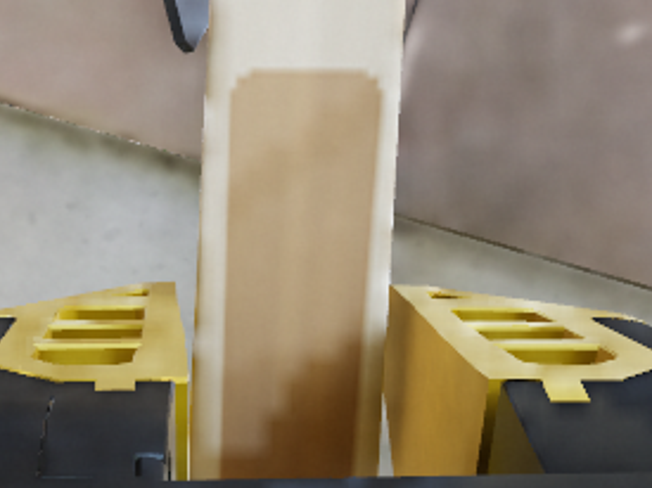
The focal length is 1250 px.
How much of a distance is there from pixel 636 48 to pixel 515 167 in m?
0.045

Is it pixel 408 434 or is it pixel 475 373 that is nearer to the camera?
pixel 475 373

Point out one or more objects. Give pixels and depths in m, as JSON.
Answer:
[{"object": "wooden spatula", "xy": [266, 140], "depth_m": 0.151}]

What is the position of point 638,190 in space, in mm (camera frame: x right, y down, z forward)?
(86, -15, 359)

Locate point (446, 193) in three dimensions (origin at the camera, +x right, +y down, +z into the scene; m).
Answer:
(0.034, -0.015, 0.364)

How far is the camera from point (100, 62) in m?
0.352

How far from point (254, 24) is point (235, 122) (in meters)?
0.012

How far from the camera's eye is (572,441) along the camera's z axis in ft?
0.362

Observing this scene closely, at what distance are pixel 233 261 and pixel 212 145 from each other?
0.016m

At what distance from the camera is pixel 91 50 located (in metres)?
0.350

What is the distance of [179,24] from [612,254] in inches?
6.08

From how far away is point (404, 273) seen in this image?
38.5cm

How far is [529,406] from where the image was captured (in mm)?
115

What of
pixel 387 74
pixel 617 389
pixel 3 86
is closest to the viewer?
pixel 617 389

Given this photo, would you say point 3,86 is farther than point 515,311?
Yes

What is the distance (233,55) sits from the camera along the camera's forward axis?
0.146 metres

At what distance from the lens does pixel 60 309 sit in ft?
0.495

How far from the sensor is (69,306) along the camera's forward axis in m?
0.152
